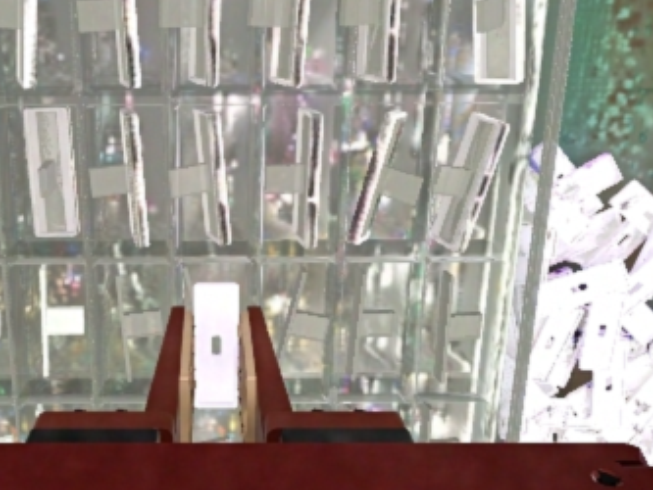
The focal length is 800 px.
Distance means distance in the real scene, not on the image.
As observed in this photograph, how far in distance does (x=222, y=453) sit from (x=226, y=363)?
8.5 cm

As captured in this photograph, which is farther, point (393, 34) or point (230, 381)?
point (230, 381)

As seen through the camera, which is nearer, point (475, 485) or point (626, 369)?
point (475, 485)

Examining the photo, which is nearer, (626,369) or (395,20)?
(395,20)

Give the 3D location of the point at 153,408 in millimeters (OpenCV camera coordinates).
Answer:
(-36, 34, 162)

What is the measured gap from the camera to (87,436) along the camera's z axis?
13.8 cm

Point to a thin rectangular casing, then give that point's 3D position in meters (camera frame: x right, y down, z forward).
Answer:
[479,155], at (0.039, -0.023, 0.214)

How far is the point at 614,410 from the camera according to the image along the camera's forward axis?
342 mm

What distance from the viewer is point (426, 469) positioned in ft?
0.43

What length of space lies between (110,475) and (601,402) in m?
0.26

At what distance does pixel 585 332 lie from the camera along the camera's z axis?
0.33m

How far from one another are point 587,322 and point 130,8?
8.86 inches

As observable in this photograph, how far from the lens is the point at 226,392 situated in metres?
0.22

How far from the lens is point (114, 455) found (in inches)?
5.07

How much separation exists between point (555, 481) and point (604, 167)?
0.692 ft

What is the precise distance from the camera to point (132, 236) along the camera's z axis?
214mm

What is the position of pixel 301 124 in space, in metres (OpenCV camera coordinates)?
(-0.007, -0.032, 0.211)

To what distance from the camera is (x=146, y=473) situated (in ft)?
0.41
